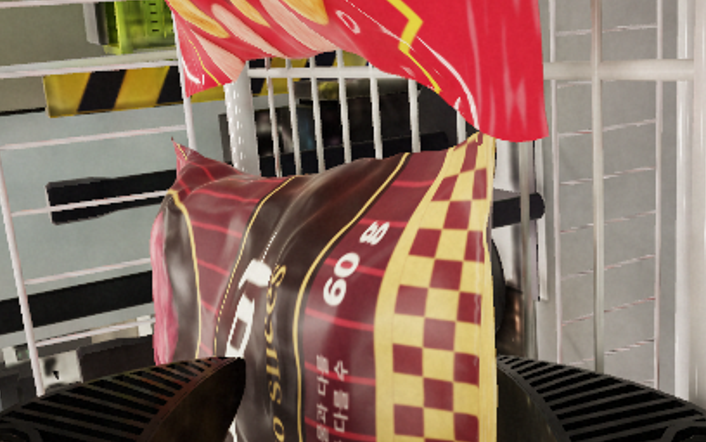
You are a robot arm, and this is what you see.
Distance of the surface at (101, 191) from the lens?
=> 4.8 feet
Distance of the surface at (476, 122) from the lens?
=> 0.4 feet
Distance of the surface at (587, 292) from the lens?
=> 4.7 feet
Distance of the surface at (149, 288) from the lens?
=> 4.0 feet
